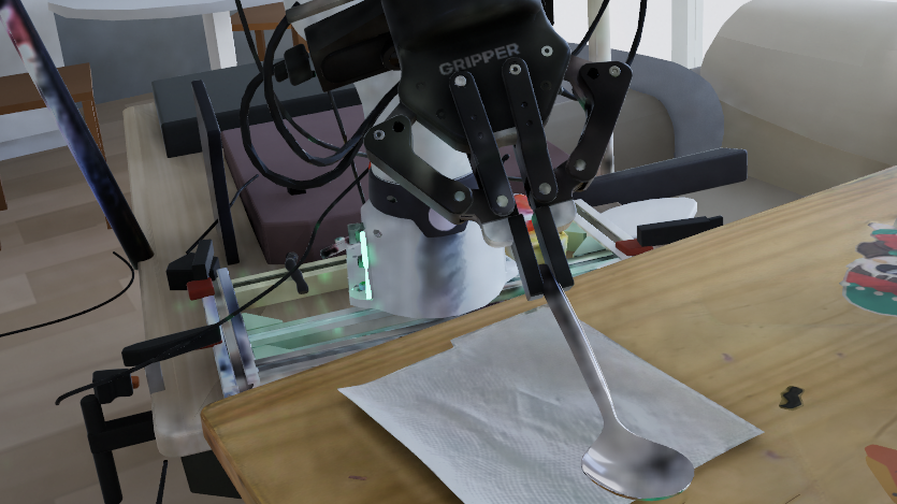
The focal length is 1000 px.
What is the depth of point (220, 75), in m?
1.927
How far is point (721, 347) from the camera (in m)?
0.543
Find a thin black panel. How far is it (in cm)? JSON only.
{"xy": [204, 116], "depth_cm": 123.8}
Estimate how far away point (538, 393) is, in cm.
51.5
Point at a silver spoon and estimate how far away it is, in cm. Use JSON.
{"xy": [655, 469], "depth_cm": 33.9}
